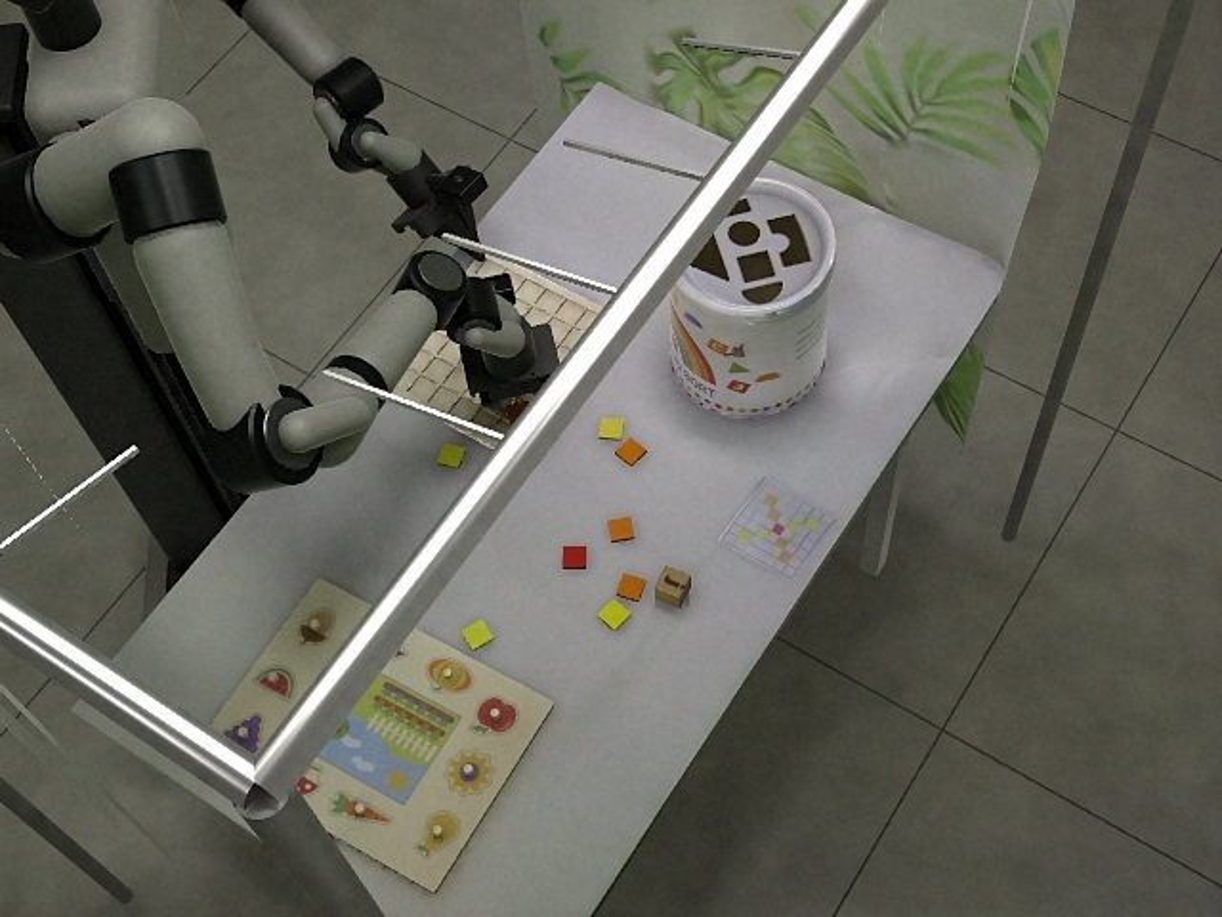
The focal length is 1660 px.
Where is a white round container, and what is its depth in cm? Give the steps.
Position in the image: (778, 383)
Opposite edges: (670, 354), (826, 347)
Size in pixels = √((826 - 670)² + (354 - 347)²) = 156 px
Physical size ≈ 17.4 cm
Depth = focal length × physical size / size in pixels = 1660 × 17.4 / 156 = 185.2 cm
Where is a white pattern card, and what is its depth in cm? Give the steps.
Position in the image: (772, 514)
Opposite edges: (741, 508), (813, 549)
Size in pixels = √((813 - 741)² + (549 - 508)²) = 83 px
Physical size ≈ 9.1 cm
Depth = focal length × physical size / size in pixels = 1660 × 9.1 / 83 = 182.0 cm
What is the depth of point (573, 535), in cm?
180.6
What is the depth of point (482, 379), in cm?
177.3
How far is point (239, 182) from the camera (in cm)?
304.0
